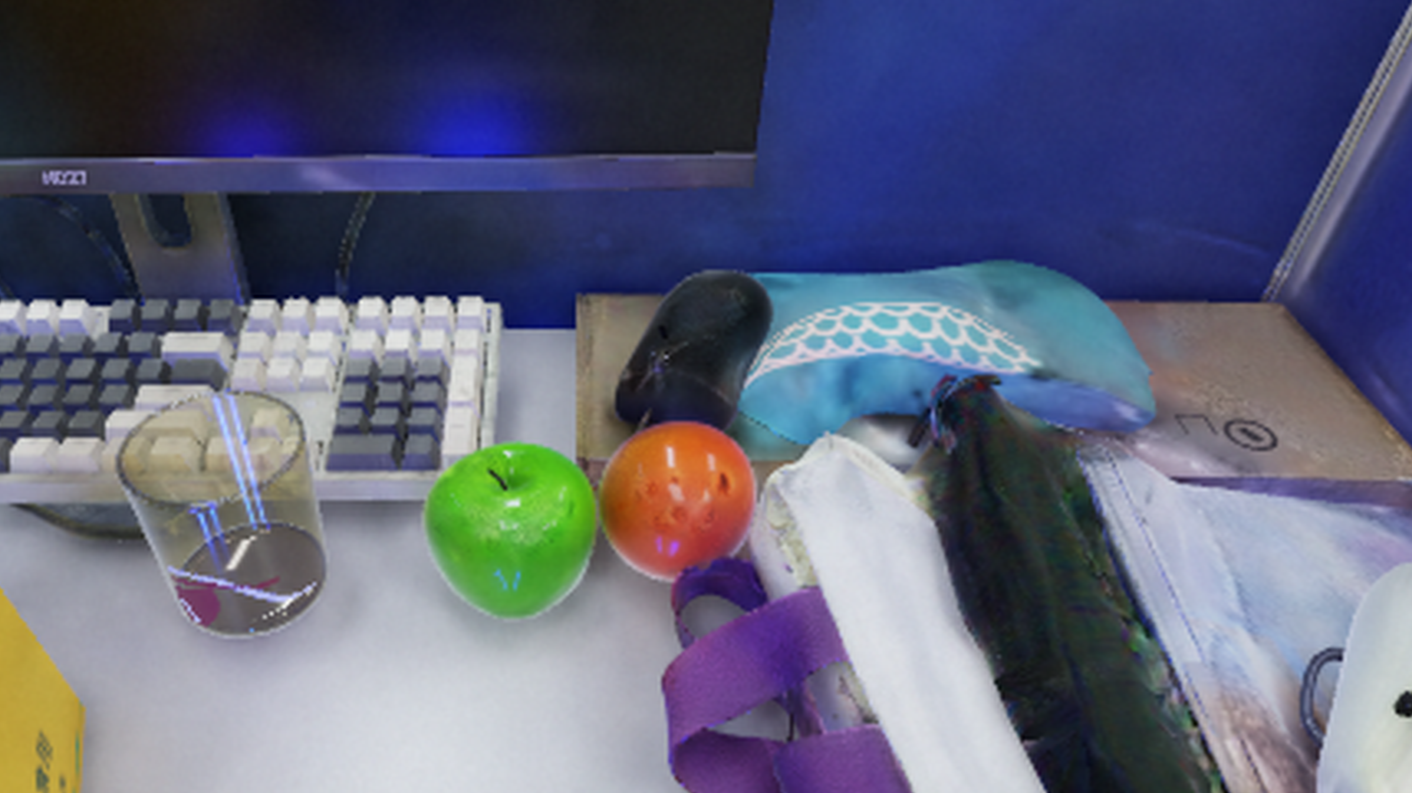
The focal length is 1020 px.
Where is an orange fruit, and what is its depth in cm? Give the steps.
Position in the image: (676, 524)
Endpoints: (606, 533), (750, 461)
Apparent span = sqrt((750 - 606)**2 + (533 - 461)**2) = 161 px
Real span ~ 7.4 cm
Depth = focal length * real span / apparent span = 1020 * 7.4 / 161 = 46.9 cm
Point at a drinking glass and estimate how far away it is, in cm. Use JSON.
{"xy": [255, 498], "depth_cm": 42.3}
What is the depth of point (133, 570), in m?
0.509
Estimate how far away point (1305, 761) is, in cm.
37.0
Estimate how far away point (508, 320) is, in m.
0.666
